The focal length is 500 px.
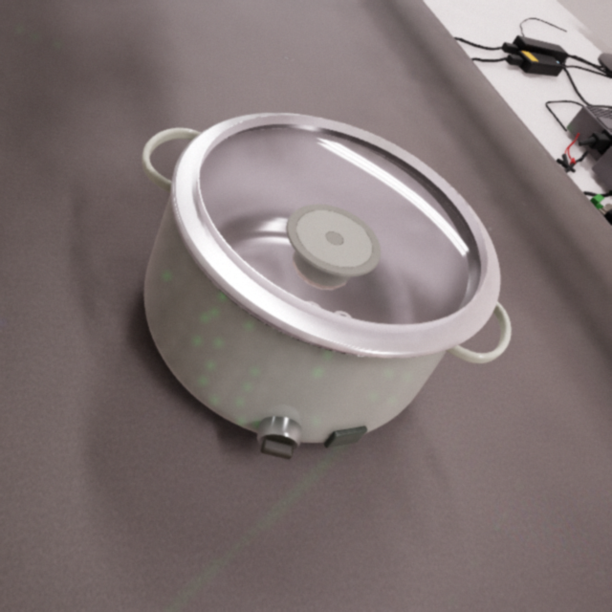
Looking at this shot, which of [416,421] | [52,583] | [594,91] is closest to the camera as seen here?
[52,583]

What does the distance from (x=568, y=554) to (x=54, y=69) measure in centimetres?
71.6

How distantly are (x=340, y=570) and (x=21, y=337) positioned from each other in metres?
0.287

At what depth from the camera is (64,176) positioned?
1.603 feet

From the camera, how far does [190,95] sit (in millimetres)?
640

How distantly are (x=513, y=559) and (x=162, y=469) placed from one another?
277 mm

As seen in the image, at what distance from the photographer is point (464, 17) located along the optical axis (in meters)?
1.229

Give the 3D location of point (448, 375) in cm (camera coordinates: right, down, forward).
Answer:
(13.8, 6.7, 48.8)

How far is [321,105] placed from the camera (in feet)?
2.387

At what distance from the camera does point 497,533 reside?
1.319ft

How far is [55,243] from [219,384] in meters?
0.216

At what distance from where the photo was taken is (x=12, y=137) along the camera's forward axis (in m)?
0.499

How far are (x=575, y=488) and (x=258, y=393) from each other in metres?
0.318

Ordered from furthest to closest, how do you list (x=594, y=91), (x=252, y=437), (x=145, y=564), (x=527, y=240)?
1. (x=594, y=91)
2. (x=527, y=240)
3. (x=252, y=437)
4. (x=145, y=564)

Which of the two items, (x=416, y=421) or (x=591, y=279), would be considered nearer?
(x=416, y=421)

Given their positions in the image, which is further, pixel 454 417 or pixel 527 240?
pixel 527 240

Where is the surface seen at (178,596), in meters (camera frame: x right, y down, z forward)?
(-0.078, 0.178, 0.309)

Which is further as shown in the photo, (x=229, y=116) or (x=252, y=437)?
(x=229, y=116)

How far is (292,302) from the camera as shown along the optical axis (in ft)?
0.923

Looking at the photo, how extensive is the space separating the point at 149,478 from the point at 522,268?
508mm

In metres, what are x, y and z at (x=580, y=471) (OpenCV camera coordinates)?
(0.254, 0.153, 0.467)

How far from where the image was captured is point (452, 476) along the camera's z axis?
42.1 centimetres

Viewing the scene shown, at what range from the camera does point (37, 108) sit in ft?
1.756
